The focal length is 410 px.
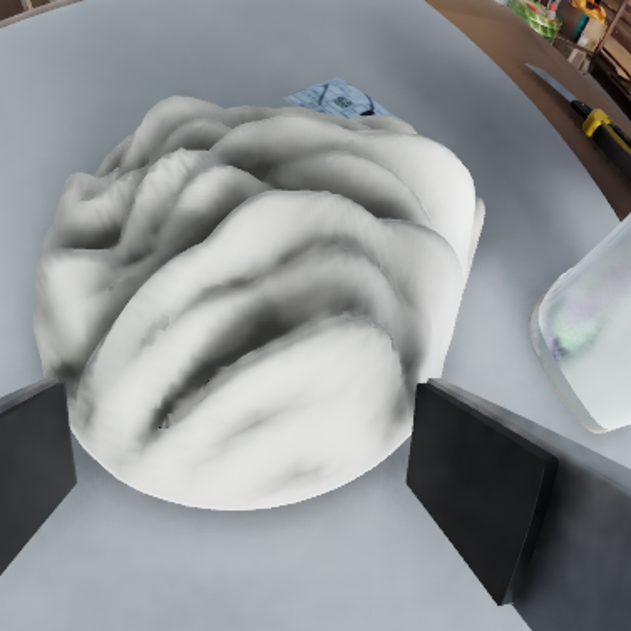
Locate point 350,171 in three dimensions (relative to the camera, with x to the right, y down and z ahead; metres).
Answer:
(0.009, -0.036, 0.099)

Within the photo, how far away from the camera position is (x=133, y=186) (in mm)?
104

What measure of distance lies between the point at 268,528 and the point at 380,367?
6.2 centimetres

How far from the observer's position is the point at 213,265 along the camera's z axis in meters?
0.087

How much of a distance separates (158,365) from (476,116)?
21.9 cm

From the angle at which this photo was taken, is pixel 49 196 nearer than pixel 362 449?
No

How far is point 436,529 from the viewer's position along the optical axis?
11.5cm

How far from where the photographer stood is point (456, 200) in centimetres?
10.9

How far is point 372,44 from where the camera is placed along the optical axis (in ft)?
0.748

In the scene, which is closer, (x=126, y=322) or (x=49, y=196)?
(x=126, y=322)

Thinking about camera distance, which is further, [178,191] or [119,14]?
[119,14]

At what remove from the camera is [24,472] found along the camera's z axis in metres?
0.063

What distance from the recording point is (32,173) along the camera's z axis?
0.150 m

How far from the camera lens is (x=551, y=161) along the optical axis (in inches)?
8.00

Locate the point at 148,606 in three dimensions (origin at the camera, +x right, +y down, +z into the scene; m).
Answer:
(-0.046, 0.086, 0.092)

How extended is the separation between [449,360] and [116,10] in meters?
0.325

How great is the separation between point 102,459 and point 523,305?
0.528 ft

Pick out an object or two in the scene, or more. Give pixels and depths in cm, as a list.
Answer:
- yellow black utility knife [608,141]: 24.2 cm
- crumpled rag [228,352]: 9.3 cm
